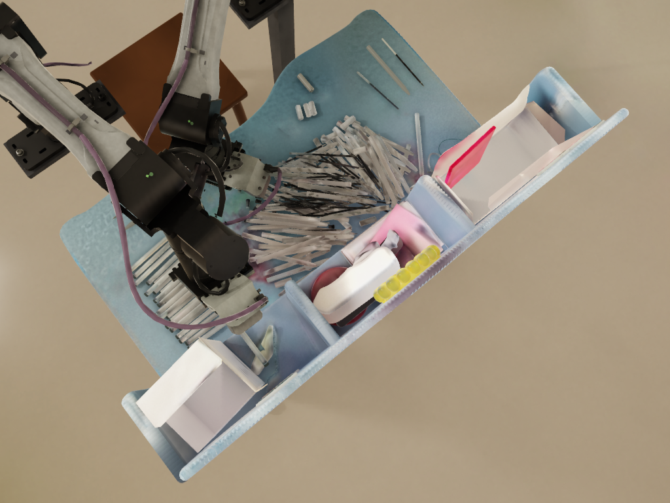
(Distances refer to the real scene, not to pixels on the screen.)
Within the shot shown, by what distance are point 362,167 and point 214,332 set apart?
39.8 centimetres

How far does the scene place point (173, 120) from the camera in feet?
2.504

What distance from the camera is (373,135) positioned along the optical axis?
104.5 centimetres

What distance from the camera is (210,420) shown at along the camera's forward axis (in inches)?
32.60

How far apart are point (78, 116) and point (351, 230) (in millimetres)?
526

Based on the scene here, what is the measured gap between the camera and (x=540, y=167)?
0.740m

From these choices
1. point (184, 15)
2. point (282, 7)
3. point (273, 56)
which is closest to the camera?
point (184, 15)

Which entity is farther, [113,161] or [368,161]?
[368,161]

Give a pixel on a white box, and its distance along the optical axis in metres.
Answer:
(211,395), 0.835 metres

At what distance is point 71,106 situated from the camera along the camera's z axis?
1.993ft

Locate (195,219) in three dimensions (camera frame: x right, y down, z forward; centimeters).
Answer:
(-15.6, -3.5, 62.8)

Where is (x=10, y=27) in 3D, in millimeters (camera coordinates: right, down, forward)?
(-345, -238, 598)

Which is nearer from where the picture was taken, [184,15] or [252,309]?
[252,309]

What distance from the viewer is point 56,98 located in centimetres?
60.3

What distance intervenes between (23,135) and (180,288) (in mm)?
405

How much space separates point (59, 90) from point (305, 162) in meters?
0.493

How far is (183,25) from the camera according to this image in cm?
72.6

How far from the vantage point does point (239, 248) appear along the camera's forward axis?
0.643m
